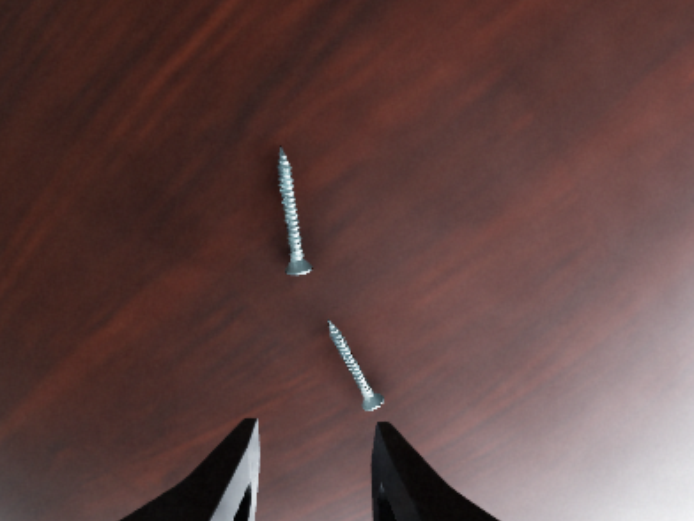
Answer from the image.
From fingertips to the point at (340, 403), what's the distance? Measure in cm. Answer in a sentence.
Distance is 5.3 cm.
By how much, and which way, is the point at (215, 429) off to the side of the gripper? Measure in cm. Tell me briefly.
Something like 3.7 cm to the left.
What is the distance between the camera and the point at (215, 429)? Measure in cm. Answer in a sentence.
The depth is 16.0 cm.
